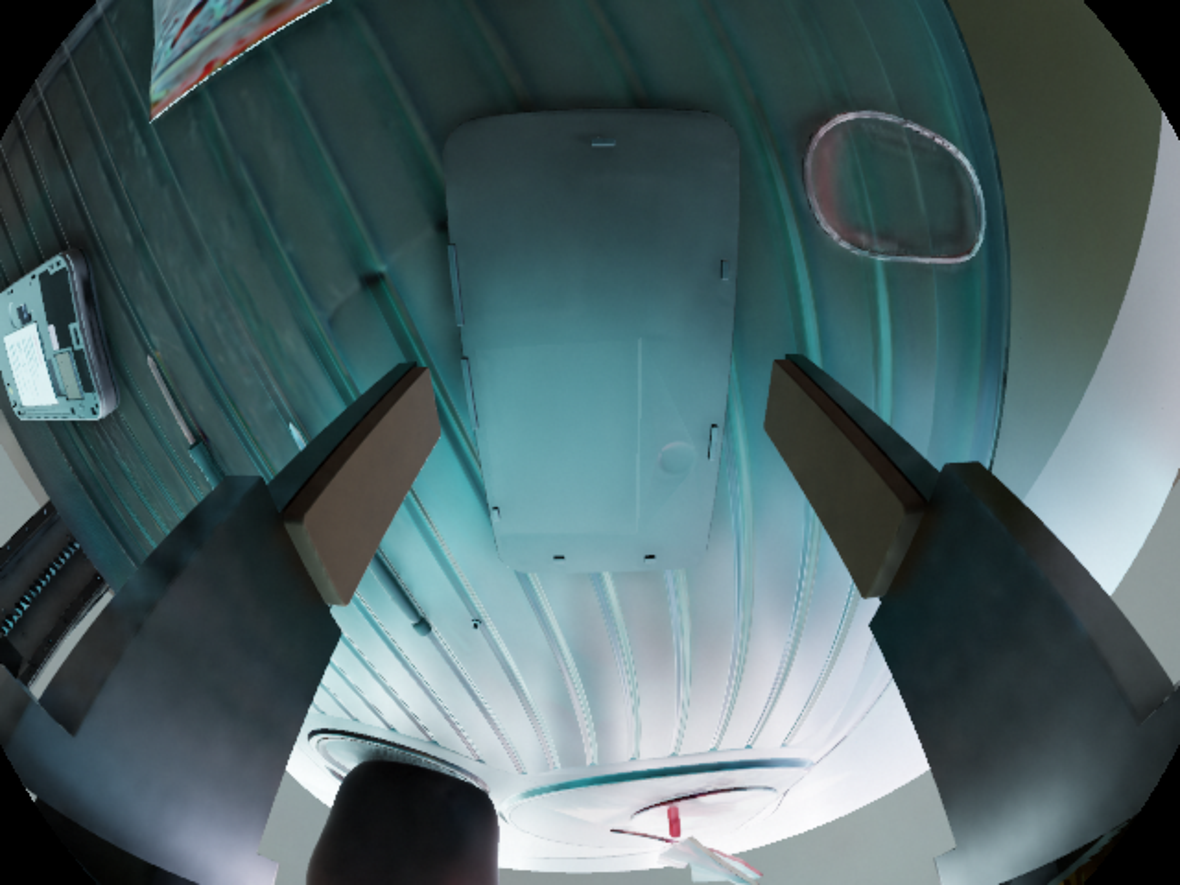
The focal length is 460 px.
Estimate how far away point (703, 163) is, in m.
0.07
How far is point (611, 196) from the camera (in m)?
0.08
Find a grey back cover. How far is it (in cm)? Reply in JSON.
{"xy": [557, 277], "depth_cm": 8.5}
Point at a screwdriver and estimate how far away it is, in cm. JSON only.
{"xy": [393, 590], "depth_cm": 12.5}
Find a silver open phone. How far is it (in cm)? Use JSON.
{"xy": [83, 373], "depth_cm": 8.1}
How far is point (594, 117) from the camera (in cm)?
6.9
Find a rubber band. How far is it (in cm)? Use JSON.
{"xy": [933, 137], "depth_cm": 6.2}
